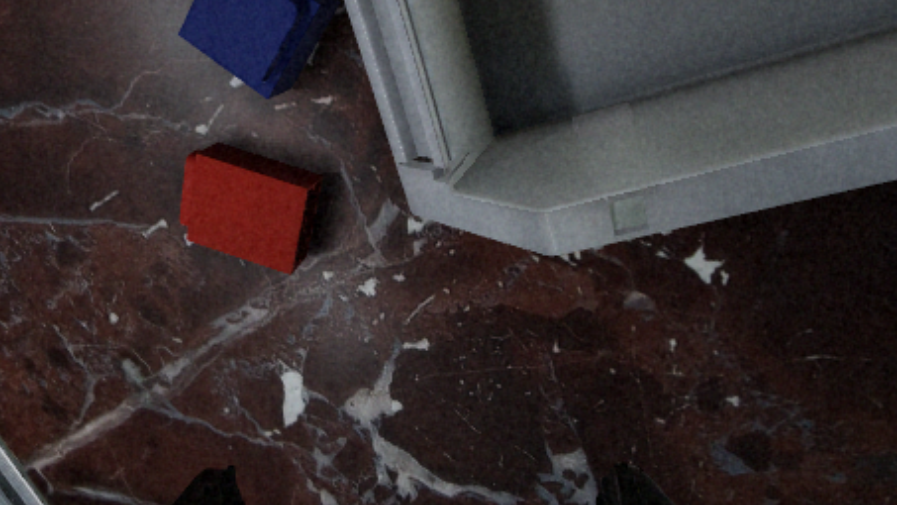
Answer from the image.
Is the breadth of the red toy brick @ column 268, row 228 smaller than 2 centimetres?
No.
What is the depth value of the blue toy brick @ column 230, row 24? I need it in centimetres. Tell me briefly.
Approximately 18.5 centimetres.
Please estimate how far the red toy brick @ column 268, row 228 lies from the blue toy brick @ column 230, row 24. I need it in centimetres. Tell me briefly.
Somewhere around 6.4 centimetres.
